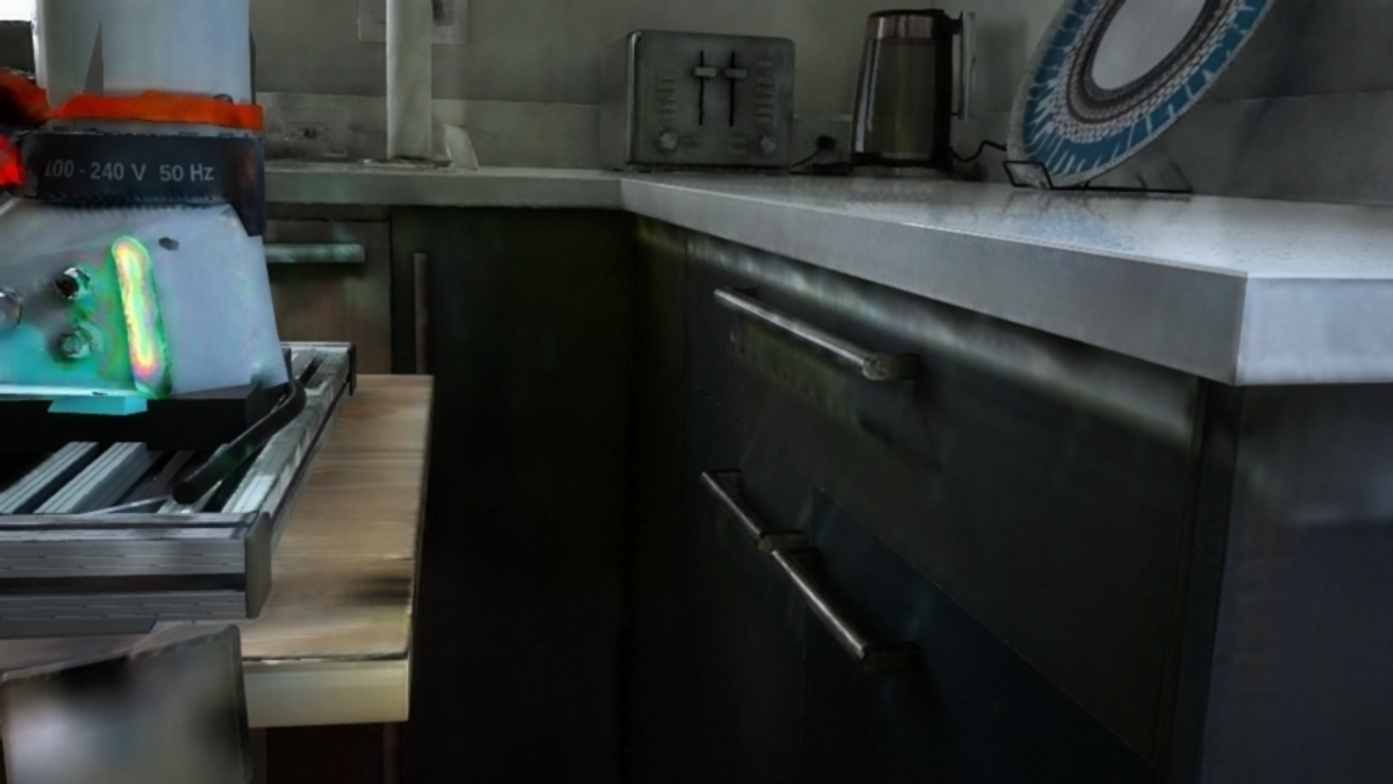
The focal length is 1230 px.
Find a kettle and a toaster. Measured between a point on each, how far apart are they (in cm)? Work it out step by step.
Kettle: pixel (905, 100), depth ≈ 185.9 cm
Toaster: pixel (691, 91), depth ≈ 177.2 cm
Offset across the image ≈ 32.4 cm
Depth offset = 185.9 - 177.2 = 8.7 cm
Distance = √(offset across the image² + depth offset²) = √(32.4² + 8.7²) = 33.5 cm
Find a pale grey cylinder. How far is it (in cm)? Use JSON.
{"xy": [407, 127], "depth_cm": 168.1}
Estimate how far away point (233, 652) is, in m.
0.436
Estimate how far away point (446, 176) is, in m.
1.388
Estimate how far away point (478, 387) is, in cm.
146.0
